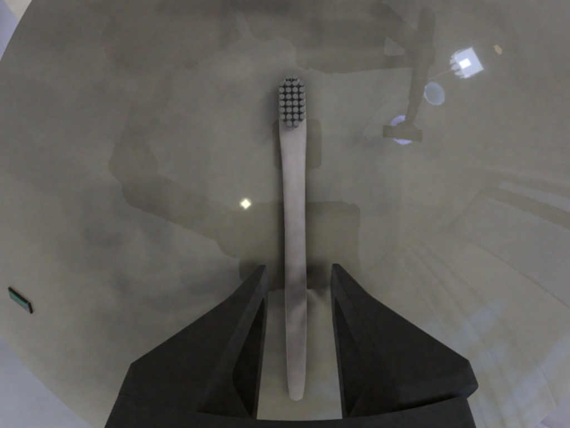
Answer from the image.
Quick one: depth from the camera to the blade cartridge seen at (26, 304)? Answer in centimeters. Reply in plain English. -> Seen from the camera, the blade cartridge seen at (26, 304) lies at a depth of 14.3cm.
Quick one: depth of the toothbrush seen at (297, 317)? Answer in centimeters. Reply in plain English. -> Seen from the camera, the toothbrush seen at (297, 317) lies at a depth of 11.7cm.
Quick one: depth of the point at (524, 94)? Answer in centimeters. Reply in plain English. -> Seen from the camera, the point at (524, 94) lies at a depth of 9.2cm.
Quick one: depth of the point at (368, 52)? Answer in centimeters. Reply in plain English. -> Seen from the camera, the point at (368, 52) lies at a depth of 9.5cm.
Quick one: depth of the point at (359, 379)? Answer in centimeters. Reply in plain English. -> Seen from the camera, the point at (359, 379) lies at a depth of 8.2cm.
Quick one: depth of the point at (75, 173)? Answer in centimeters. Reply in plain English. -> Seen from the camera, the point at (75, 173) lies at a depth of 11.5cm.
